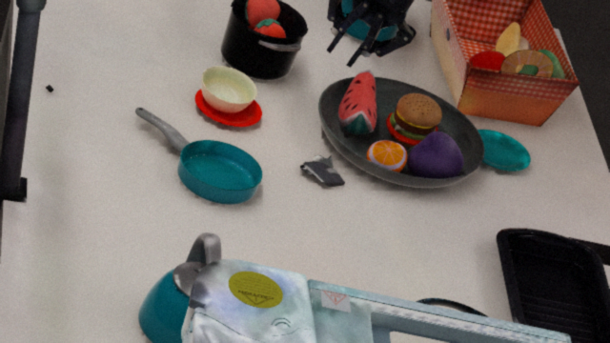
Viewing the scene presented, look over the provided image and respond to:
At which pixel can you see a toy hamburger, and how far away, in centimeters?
[407,127], 300.4 centimeters

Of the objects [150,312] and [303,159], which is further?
[303,159]

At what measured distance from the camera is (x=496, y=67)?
3.136 metres

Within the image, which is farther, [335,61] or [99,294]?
[335,61]

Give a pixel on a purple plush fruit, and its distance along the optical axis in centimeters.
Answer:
(425,160), 292.3 centimeters

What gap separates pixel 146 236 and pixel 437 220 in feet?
1.465

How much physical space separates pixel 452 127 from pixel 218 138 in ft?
1.247

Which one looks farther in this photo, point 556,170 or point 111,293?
point 556,170

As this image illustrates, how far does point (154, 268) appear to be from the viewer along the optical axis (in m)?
2.626

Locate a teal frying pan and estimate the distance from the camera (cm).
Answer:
[218,169], 284.3 cm

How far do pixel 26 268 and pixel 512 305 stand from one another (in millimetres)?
638

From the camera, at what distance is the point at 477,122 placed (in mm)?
3153

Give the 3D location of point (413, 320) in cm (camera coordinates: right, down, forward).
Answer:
(12.1, 16.6, 234.7)

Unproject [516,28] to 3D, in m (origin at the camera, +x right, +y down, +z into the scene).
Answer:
(0.328, -0.223, 3.262)

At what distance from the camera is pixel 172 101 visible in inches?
116.21

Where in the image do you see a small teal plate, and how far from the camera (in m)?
[500,157], 3.082 m

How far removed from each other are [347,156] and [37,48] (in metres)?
0.463

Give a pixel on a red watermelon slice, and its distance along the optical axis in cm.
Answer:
[363, 119], 295.2 cm

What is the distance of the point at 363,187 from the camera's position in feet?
9.567

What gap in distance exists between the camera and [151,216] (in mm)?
2712

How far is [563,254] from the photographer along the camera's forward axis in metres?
2.901

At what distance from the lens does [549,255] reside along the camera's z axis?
2.901 metres

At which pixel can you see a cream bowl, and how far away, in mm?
(216,82), 2993 mm
